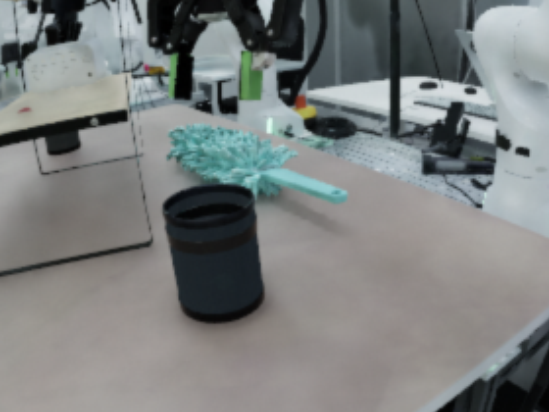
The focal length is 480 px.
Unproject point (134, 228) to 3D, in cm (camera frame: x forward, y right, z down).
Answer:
(60.0, -17.9, 2.7)

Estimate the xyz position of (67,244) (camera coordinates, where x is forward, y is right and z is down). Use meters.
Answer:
(0.573, -0.262, 0.044)

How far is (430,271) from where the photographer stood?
457mm

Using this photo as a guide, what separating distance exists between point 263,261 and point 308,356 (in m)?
0.156

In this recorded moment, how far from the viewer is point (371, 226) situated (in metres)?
0.558

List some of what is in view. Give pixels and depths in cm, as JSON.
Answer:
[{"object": "turquoise chenille duster", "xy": [255, 173], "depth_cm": 64.0}, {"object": "dark cylindrical container", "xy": [195, 214], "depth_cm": 44.3}]

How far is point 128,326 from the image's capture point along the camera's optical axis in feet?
1.343

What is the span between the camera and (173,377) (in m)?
0.346

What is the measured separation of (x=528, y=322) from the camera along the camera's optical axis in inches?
14.40

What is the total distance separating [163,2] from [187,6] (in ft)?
0.121

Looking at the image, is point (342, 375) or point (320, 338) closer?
point (342, 375)

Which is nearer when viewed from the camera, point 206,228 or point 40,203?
point 206,228

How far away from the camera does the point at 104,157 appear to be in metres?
0.917

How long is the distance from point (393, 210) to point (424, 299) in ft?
0.646

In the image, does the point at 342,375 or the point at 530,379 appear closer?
the point at 342,375

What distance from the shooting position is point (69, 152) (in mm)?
984

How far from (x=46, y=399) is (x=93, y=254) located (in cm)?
23.3

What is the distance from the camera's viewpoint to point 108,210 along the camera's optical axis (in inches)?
26.06
